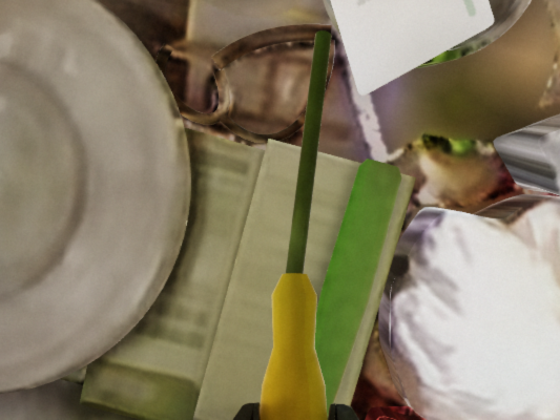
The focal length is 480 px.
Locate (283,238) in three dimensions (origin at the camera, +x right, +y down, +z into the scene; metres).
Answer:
(0.001, 0.010, 0.172)

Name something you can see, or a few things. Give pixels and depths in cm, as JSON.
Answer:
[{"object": "green bar", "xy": [351, 280], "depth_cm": 16.1}]

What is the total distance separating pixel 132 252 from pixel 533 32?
6.84 inches

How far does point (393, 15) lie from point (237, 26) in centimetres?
6.3

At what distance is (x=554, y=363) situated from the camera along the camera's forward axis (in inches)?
6.20

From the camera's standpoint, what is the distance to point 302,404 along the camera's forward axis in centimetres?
8.4

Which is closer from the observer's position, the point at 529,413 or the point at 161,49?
the point at 529,413

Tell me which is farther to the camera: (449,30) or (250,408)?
(449,30)

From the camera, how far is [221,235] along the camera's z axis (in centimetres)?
17.6

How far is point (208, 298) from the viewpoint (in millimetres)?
177

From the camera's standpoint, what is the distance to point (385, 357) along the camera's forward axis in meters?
0.194

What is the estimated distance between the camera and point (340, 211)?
0.562ft

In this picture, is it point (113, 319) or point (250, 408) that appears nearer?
point (250, 408)

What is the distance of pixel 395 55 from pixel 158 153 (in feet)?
0.283

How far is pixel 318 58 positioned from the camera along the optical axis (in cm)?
10.2

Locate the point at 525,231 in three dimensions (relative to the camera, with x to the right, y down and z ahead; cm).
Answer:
(8.8, 0.8, 16.8)

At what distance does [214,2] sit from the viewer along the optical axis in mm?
189

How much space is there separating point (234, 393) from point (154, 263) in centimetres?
5.7
